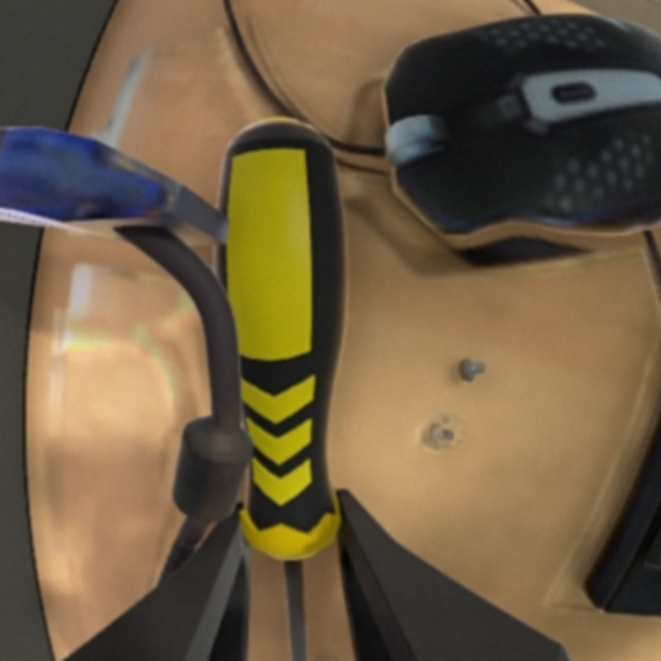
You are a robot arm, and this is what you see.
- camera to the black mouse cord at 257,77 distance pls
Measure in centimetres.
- 10.1 cm.
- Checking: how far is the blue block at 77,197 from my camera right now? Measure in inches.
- 2.1 in.
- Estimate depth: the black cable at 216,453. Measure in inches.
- 2.8 in.
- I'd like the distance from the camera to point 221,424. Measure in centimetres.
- 7.4 cm.
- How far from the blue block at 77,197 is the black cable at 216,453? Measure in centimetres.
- 5.0 cm.
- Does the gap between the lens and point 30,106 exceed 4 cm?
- Yes.
